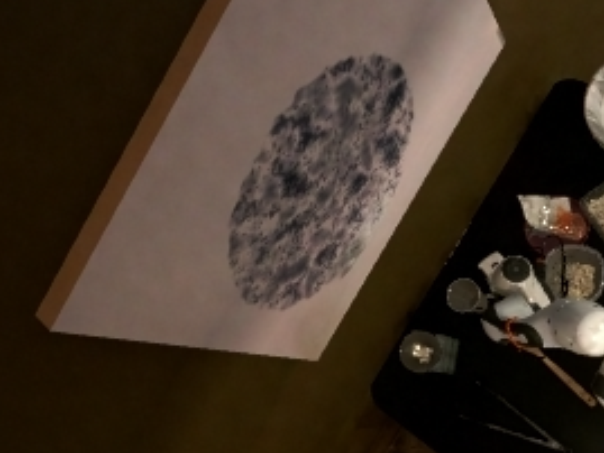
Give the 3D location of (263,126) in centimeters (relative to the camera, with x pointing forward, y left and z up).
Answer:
(101.5, 5.6, 15.7)

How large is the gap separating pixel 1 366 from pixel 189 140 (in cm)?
42.9

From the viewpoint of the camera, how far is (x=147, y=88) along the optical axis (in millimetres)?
889

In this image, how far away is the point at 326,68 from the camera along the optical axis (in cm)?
105.8

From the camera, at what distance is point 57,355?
0.989 m

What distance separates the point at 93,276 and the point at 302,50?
0.470 meters

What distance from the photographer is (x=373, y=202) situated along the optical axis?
136.7 cm

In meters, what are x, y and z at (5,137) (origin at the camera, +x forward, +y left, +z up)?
(0.782, 0.351, 0.103)

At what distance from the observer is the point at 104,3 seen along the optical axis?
0.794m

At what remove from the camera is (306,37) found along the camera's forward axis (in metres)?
0.992

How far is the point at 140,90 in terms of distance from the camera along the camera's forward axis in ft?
2.896

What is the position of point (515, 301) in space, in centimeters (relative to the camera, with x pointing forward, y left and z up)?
(145.1, -52.3, -18.6)

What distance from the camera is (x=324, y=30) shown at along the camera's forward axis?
3.326ft

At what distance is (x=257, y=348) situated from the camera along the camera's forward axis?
129.9 centimetres
